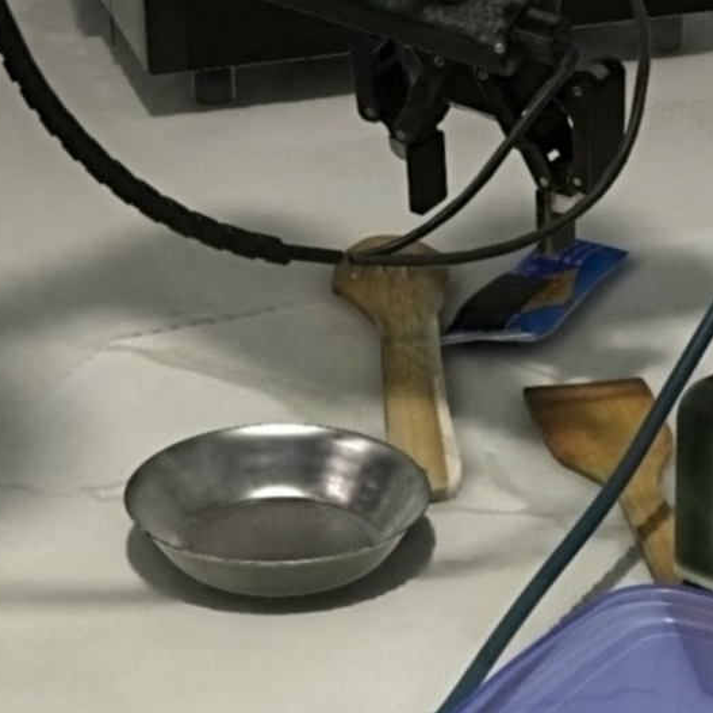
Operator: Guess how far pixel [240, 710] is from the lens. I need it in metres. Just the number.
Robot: 1.48
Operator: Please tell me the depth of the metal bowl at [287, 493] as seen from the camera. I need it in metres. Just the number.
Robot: 1.65
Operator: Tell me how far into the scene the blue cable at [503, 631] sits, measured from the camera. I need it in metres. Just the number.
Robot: 1.47
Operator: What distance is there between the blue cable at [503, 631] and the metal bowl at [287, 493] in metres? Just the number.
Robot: 0.20
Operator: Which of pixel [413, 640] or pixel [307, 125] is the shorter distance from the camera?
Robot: pixel [413, 640]
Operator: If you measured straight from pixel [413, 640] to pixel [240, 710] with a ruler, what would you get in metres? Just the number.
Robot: 0.09
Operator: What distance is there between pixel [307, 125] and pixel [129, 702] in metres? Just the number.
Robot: 0.65
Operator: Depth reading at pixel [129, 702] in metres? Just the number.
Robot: 1.49
